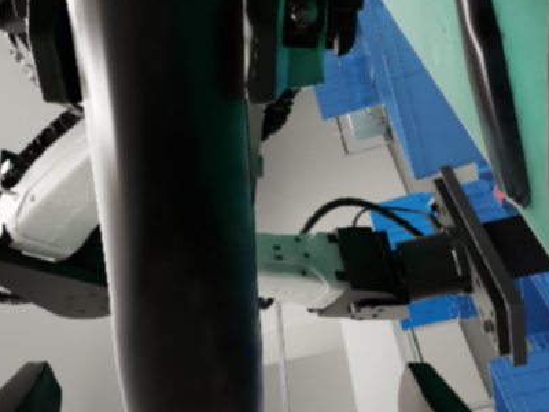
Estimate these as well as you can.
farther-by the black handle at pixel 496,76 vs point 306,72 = 24.0 cm
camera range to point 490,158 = 43.1 cm
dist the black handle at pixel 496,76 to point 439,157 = 100.0 cm
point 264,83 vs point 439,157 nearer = point 264,83
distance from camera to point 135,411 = 15.0 cm
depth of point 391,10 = 80.5 cm
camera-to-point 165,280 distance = 12.1 cm
